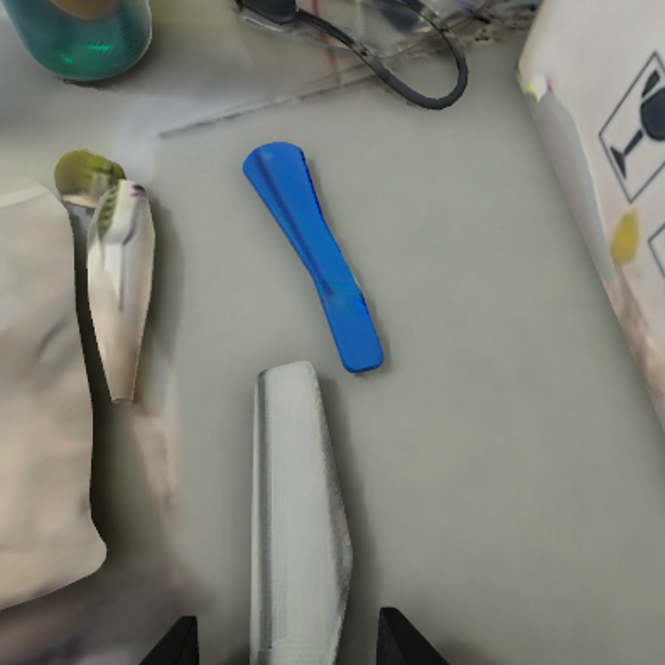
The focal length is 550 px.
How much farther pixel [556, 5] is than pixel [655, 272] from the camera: 2.4 cm.
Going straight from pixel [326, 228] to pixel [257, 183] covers 2.4 cm.
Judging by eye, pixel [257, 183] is 15.1 cm from the camera.
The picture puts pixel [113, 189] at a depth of 13.9 cm.
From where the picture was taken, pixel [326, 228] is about 14.7 cm away.
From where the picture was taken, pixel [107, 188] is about 13.9 cm away.
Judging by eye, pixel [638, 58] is 12.9 cm from the camera.
